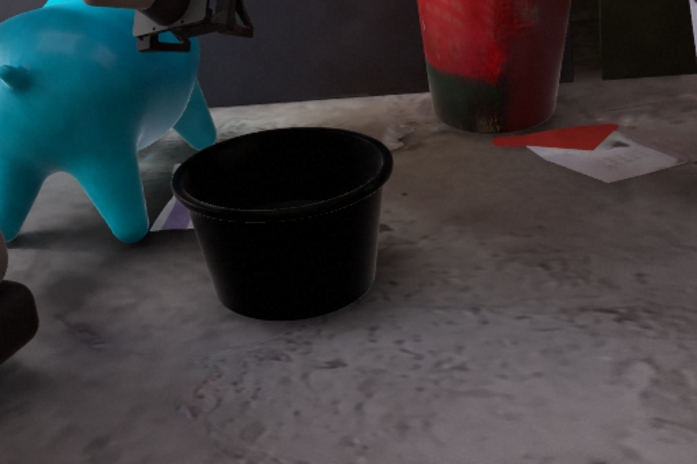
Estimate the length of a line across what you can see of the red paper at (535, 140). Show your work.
Actual span ≈ 16.7 cm
Edge pixels: (492, 144), (608, 136)
Span in pixels = √((608 - 492)² + (144 - 136)²) = 116 px
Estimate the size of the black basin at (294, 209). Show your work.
Actual span ≈ 20.6 cm
Edge pixels: (192, 224), (380, 224)
Span in pixels = 380 - 192 = 188 px
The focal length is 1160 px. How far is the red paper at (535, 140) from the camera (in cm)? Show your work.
Depth = focal length · actual span / span in pixels = 1160 · 16.7 / 116 = 167.0 cm
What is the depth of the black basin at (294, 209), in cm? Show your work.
Depth = focal length · actual span / span in pixels = 1160 · 20.6 / 188 = 127.1 cm
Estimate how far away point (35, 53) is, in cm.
141.1
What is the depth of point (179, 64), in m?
1.57
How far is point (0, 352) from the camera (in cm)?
113.1
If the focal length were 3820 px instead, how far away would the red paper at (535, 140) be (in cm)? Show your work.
Depth = focal length · actual span / span in pixels = 3820 · 16.7 / 116 = 549.9 cm
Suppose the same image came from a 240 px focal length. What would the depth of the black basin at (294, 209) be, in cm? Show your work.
Depth = focal length · actual span / span in pixels = 240 · 20.6 / 188 = 26.3 cm
